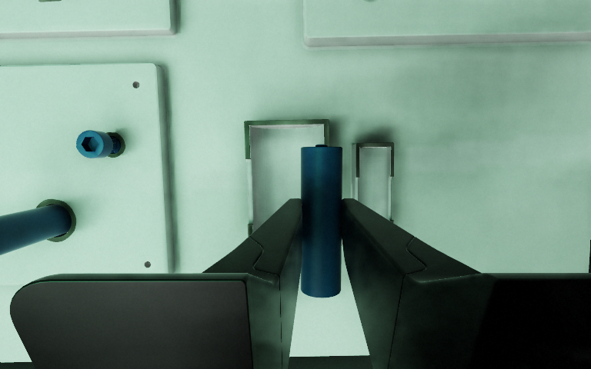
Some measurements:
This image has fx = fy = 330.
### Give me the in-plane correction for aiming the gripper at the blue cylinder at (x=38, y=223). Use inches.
4.8 inches left and 0.8 inches down to line up with the blue cylinder at (x=38, y=223).

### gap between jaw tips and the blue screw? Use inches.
4.0 inches.

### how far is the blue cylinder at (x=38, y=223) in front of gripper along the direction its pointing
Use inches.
Around 1.1 inches forward.

